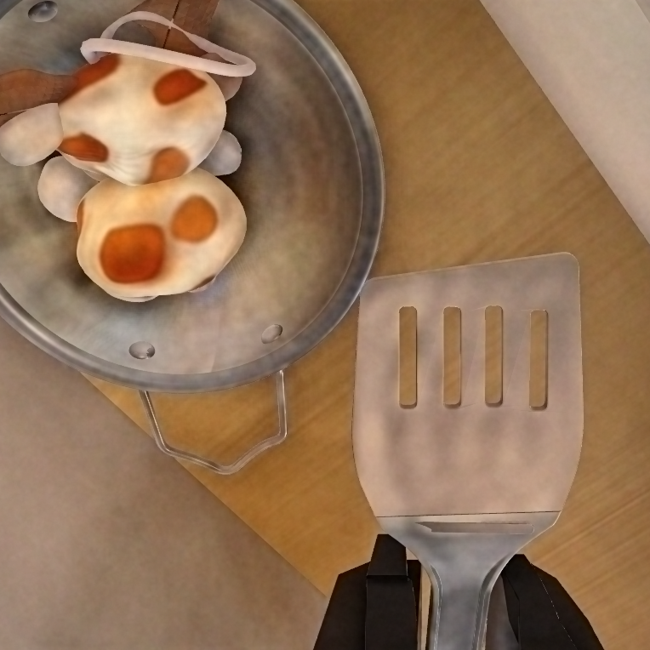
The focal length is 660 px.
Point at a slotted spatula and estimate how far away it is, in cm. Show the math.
Position in the image: (458, 510)
Edge pixels: (353, 456), (580, 449)
Apparent size = sqrt((580 - 353)**2 + (456 - 449)**2) = 227 px
Physical size ~ 3.6 cm
Distance = focal length * physical size / apparent size = 660 * 3.6 / 227 = 10.5 cm
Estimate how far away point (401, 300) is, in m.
0.103
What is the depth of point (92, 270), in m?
0.144
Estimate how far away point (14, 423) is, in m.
0.160
